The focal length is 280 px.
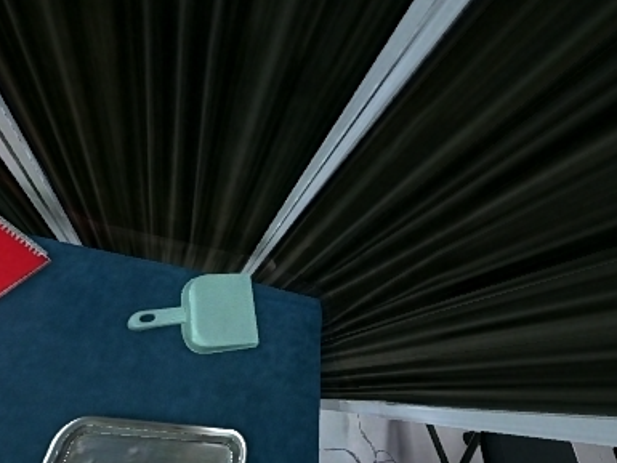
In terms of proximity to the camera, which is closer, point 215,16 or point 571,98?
point 571,98

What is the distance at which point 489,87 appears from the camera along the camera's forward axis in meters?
0.32

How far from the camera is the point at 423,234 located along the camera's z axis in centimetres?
44.0

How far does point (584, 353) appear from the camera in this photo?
1.177 ft

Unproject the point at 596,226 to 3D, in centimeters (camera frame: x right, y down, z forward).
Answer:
(29.2, -0.3, 30.7)

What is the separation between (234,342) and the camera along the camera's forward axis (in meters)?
0.48

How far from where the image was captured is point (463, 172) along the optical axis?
369 mm

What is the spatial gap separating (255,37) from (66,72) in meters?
0.25

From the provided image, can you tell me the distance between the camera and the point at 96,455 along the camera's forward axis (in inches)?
13.66

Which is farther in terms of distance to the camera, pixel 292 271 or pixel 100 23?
pixel 292 271

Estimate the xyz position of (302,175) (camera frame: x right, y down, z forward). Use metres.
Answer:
(-0.014, -0.102, 0.534)

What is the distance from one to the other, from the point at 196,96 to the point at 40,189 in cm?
41.2

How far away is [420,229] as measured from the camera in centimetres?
44.0

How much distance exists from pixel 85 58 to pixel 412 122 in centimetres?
41.6

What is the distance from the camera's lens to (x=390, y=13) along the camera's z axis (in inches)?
12.60

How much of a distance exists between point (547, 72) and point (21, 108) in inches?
25.43
